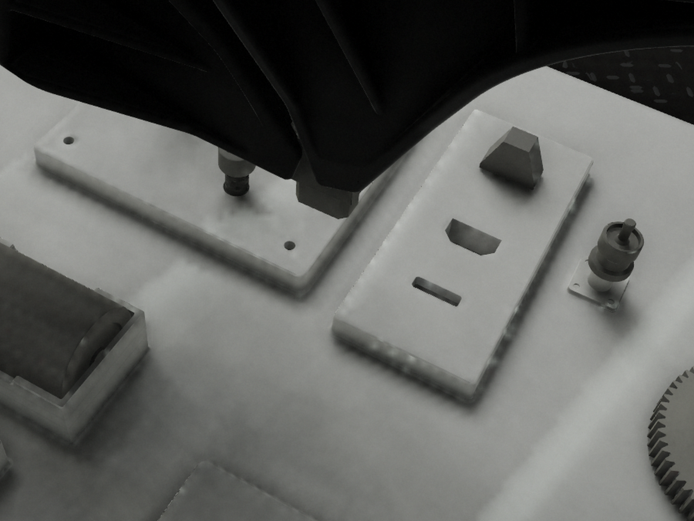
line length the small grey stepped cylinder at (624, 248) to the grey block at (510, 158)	54 mm.
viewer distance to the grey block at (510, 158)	346 mm.
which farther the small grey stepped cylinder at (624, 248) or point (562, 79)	Point (562, 79).
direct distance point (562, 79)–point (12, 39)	239 mm.
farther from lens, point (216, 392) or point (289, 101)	Point (216, 392).
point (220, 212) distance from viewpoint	331 mm.
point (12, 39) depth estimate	241 mm.
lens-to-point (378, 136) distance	218 mm.
